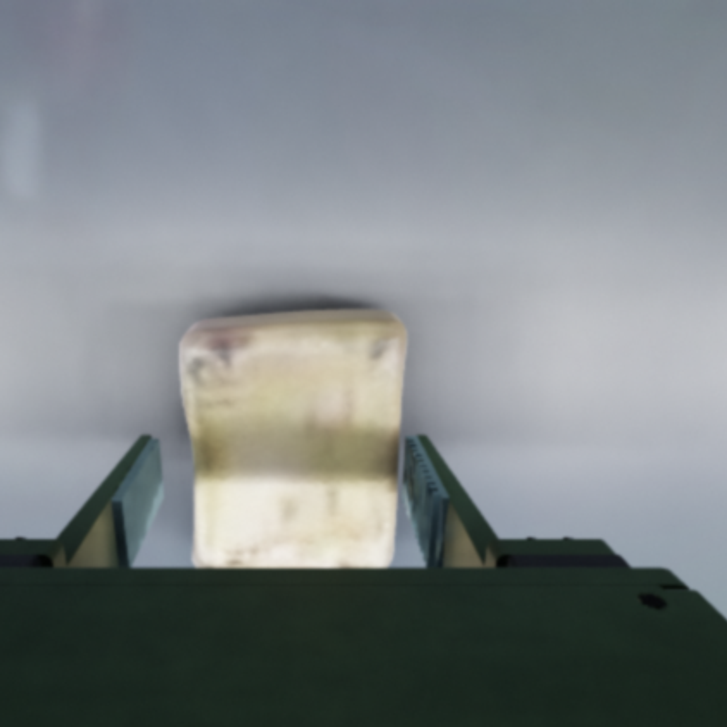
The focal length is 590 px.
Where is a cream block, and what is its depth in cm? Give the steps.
Pixel: (304, 409)
Edge pixels: (191, 438), (399, 438)
Apparent size = 399 - 191 = 208 px
Physical size ≈ 7.1 cm
Distance = focal length × physical size / apparent size = 590 × 7.1 / 208 = 20.1 cm
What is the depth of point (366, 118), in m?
0.191
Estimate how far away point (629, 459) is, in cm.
23.0
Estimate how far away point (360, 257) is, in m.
0.205
